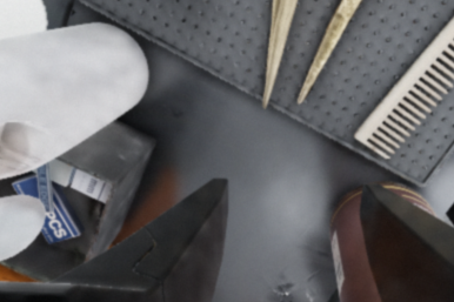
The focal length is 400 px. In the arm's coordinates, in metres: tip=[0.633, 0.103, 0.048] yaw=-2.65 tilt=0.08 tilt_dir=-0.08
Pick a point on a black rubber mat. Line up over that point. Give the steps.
Black rubber mat: pixel (396, 7)
Where the gripper would land: (295, 87)
Gap right in the image ≈ 0.056 m
Gap up in the image ≈ 0.049 m
Image right, in the arm's axes = (cos(yaw), sin(yaw)) = (cos(-2.65), sin(-2.65)) = (-0.882, -0.472)
Image up, in the arm's axes = (-sin(yaw), cos(yaw)) = (0.472, -0.882)
Move = gap right × image right + gap up × image up = 0.056 × (-0.882, -0.472) + 0.049 × (0.472, -0.882) = (-0.026, -0.070) m
Target = tip + move = (0.633, 0.103) + (-0.026, -0.070) = (0.607, 0.033) m
Length of the move = √((-0.026)² + (-0.070)²) = 0.075 m
Already lined up (within 0.02 m)? 0.075 ≥ 0.02, so no
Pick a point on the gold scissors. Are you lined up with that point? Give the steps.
Gold scissors: pixel (340, 22)
Where the gripper would land: (295, 87)
Gap right in the image ≈ 0.024 m
Gap up in the image ≈ 0.040 m
Image right, in the arm's axes = (cos(yaw), sin(yaw)) = (cos(-2.65), sin(-2.65)) = (-0.882, -0.472)
Image up, in the arm's axes = (-sin(yaw), cos(yaw)) = (0.472, -0.882)
Move = gap right × image right + gap up × image up = 0.024 × (-0.882, -0.472) + 0.040 × (0.472, -0.882) = (-0.002, -0.047) m
Target = tip + move = (0.633, 0.103) + (-0.002, -0.047) = (0.631, 0.056) m
Length of the move = √((-0.002)² + (-0.047)²) = 0.047 m
Lined up (within 0.02 m)? 0.047 ≥ 0.02, so no
